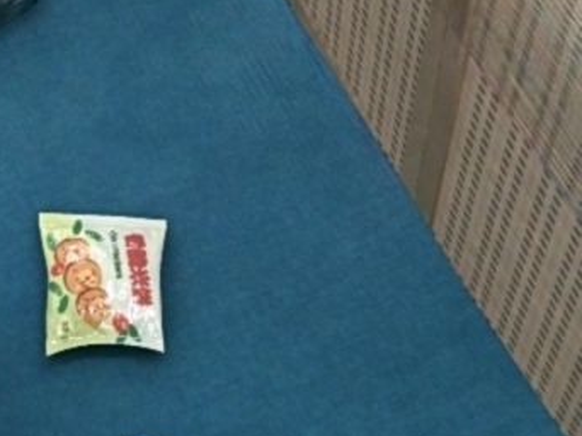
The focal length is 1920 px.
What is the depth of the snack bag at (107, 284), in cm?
133.7
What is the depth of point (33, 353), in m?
1.333
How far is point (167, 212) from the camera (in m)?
1.395
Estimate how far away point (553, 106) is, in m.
1.741
